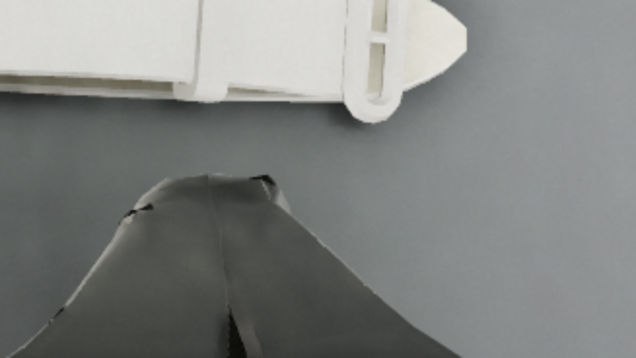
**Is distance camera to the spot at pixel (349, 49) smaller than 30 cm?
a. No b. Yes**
b

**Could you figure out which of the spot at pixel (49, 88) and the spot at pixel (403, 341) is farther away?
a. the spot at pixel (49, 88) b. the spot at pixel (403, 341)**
a

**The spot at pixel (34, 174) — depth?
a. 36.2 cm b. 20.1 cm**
b

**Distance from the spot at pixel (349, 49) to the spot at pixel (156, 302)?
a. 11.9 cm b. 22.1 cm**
a

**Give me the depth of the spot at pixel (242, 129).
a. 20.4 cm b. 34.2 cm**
a

